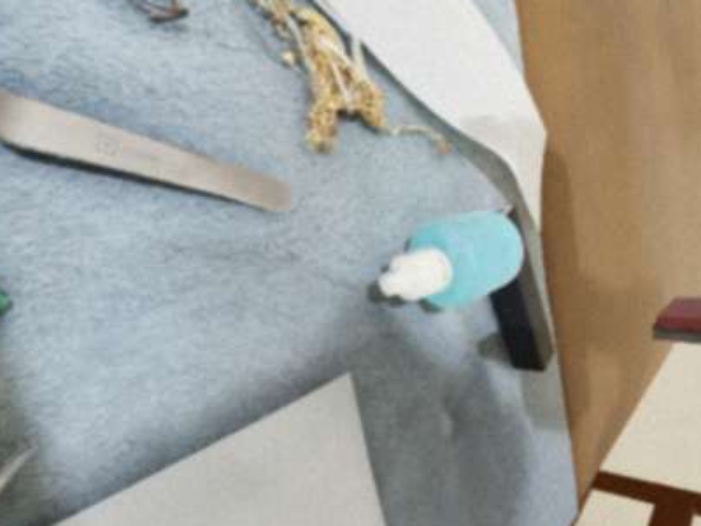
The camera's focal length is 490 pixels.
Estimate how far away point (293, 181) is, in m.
0.164
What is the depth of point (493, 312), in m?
0.263
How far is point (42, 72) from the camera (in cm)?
11.3
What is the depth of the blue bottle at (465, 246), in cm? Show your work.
Actual span: about 3.3 cm
Endpoints: (455, 215), (482, 296)
Span in the image = sqrt((482 - 455)^2 + (296 - 215)^2) = 85 px
Distance from the camera = focal length * actual span / span in the image = 490 * 3.3 / 85 = 19.0 cm
